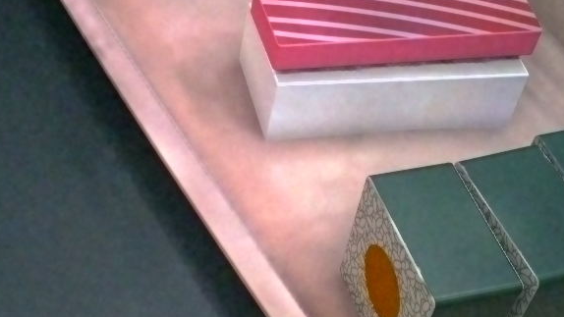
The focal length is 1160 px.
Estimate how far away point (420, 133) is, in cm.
32.7
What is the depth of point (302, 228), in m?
0.30
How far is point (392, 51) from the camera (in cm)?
30.9
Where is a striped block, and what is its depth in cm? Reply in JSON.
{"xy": [457, 10], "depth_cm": 31.6}
